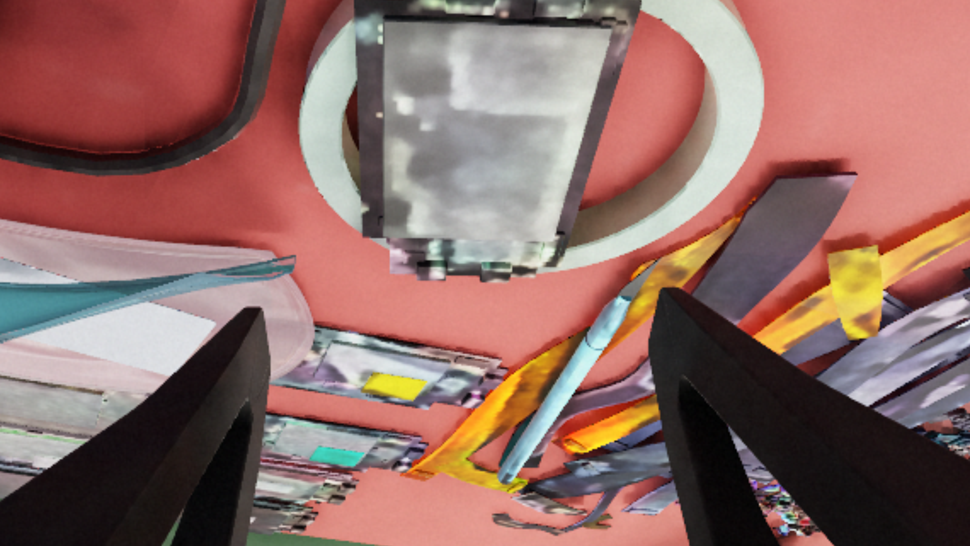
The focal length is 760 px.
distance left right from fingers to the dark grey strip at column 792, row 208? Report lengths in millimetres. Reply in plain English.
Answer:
The arm's lateral step to align the jaws with the dark grey strip at column 792, row 208 is 90 millimetres to the right.
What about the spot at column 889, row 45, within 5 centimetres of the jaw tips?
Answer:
no
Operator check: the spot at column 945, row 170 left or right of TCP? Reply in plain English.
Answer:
Horizontally, the spot at column 945, row 170 is offset from the gripper to the right.
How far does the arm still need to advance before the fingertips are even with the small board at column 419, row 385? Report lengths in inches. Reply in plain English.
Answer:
Counting only the direction the gripper points, the small board at column 419, row 385 is ahead of the jaw tips by 3.8 inches.
